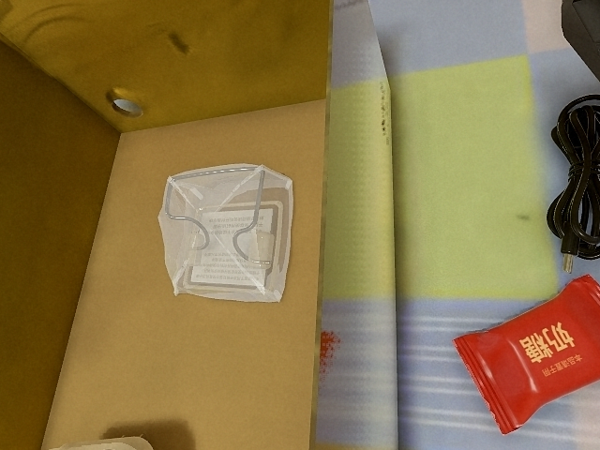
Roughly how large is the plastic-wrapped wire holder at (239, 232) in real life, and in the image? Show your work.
Actual size ≈ 7.8 cm
Edges: (219, 299), (228, 165)
Apparent size = √((228 - 219)² + (299 - 165)²) = 134 px
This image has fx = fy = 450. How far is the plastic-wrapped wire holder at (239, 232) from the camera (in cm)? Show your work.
Distance from the camera = focal length · actual size / apparent size = 450 · 7.8 / 134 = 26.2 cm
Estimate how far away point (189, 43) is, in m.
0.259
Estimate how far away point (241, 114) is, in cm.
31.7
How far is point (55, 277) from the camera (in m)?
0.288
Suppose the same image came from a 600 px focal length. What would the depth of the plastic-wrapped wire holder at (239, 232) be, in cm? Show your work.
Distance from the camera = focal length · actual size / apparent size = 600 · 7.8 / 134 = 34.9 cm
